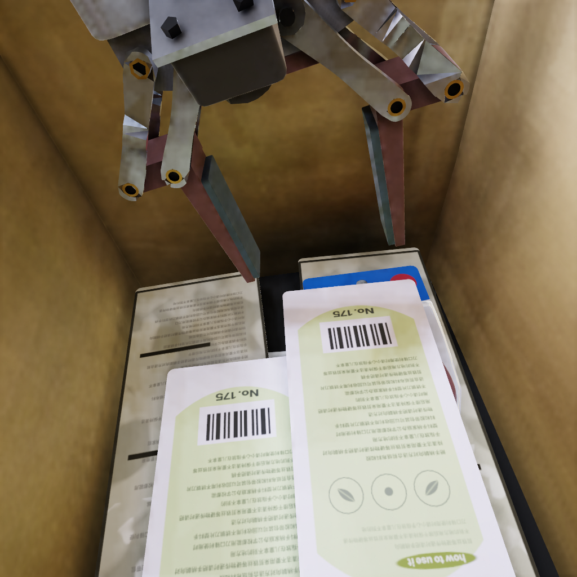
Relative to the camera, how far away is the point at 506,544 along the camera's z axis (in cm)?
18.0

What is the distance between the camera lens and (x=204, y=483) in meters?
0.196

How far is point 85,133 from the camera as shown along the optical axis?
0.222 meters

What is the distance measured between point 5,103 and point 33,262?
0.248ft

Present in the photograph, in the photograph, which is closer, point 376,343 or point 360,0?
point 360,0

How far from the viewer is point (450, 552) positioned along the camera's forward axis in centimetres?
16.0

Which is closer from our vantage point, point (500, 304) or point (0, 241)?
point (0, 241)

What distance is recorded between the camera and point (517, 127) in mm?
187

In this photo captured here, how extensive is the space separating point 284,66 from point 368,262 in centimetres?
21.3

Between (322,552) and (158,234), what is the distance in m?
0.217

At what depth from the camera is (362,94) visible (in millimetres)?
129

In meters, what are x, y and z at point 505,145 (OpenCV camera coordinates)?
(0.108, -0.072, 0.200)

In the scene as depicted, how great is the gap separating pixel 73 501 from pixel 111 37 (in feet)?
0.668

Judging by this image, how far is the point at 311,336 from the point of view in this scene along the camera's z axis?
23.0cm

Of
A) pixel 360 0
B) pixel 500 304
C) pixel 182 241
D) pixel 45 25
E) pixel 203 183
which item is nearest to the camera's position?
pixel 360 0

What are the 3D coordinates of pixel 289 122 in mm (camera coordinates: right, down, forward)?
(0, -94, 227)

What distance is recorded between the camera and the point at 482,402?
9.66 inches

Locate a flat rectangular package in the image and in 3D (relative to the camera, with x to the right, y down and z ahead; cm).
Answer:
(373, 492), at (3.7, 9.0, 17.6)
